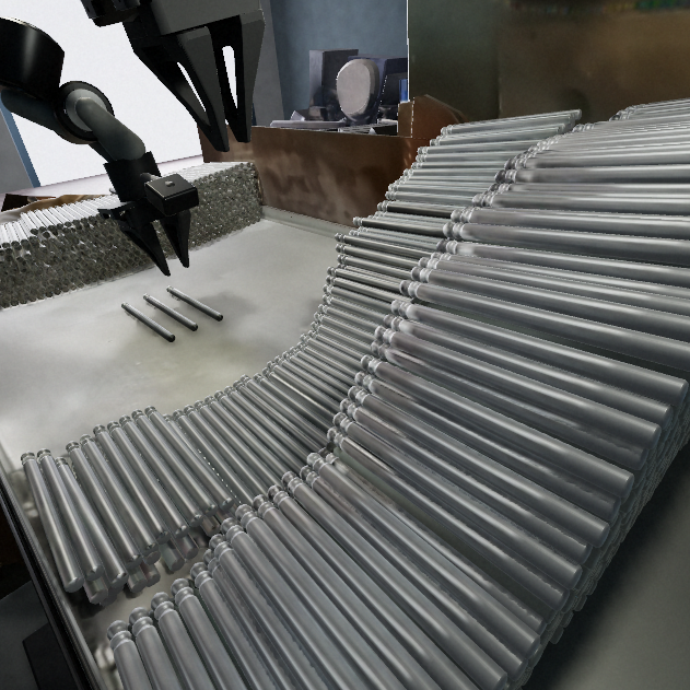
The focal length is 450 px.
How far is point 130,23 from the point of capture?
27.6 centimetres

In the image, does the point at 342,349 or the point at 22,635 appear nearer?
the point at 342,349

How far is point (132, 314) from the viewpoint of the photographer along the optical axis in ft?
1.965

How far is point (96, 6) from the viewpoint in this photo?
0.256m

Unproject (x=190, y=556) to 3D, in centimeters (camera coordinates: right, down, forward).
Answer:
(-9.9, 13.5, 29.1)

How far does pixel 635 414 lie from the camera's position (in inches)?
6.56

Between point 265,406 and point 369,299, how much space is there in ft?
0.449

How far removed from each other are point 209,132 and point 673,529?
0.412 meters

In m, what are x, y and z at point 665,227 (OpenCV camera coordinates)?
(0.134, -0.049, 0.189)

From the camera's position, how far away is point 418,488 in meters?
0.220

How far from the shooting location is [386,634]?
181 mm

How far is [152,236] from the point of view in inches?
21.55

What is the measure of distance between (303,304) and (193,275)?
22.6 cm

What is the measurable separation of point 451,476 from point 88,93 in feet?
1.719

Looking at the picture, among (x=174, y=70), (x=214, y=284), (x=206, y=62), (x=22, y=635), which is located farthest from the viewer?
(x=22, y=635)

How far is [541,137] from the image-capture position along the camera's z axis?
42.7cm

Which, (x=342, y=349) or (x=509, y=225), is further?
(x=342, y=349)
